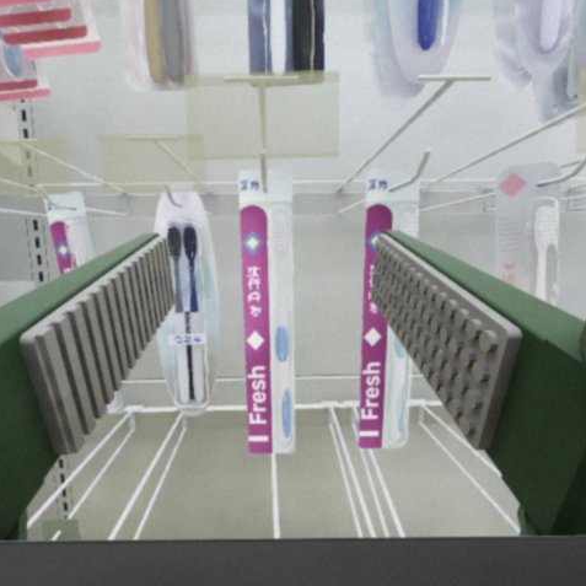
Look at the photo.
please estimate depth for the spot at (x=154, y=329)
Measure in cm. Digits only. 9.5
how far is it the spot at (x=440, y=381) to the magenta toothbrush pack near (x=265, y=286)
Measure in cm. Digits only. 23.6
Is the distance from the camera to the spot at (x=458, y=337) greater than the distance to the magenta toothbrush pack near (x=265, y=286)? no
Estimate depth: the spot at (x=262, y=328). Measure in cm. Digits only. 30.5
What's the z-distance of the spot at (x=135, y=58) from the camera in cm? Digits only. 29.7
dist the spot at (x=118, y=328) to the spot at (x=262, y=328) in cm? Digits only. 23.3
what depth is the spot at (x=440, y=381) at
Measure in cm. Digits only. 7.1
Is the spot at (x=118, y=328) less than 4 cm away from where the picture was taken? no
